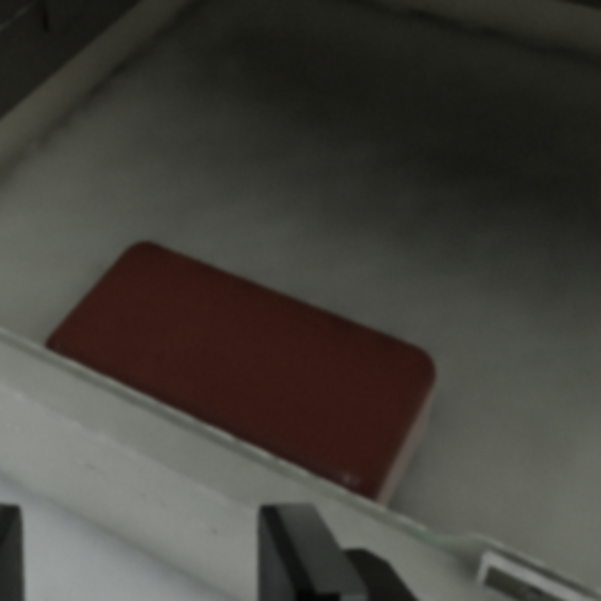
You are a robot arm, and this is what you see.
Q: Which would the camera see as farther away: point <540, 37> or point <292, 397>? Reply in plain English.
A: That's point <540, 37>.
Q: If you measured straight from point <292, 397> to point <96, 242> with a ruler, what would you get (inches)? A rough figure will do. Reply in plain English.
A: 5 in
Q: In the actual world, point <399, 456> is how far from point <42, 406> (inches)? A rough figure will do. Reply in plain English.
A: I get 4 in.
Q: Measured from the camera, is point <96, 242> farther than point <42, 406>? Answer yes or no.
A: yes
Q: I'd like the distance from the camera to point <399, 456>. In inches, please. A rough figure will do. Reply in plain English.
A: Approximately 11 in.
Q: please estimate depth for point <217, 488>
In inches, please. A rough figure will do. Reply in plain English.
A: Depth: 10 in.
